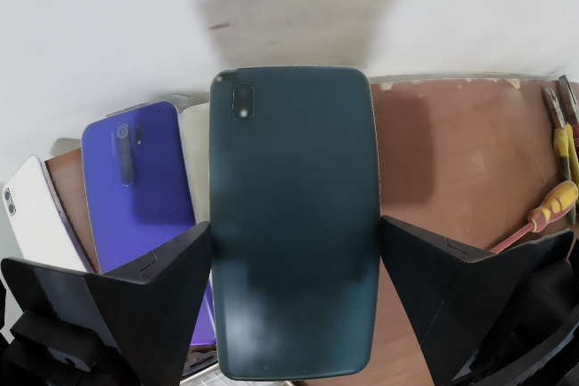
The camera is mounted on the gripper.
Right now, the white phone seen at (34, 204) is 19 cm from the gripper tips.
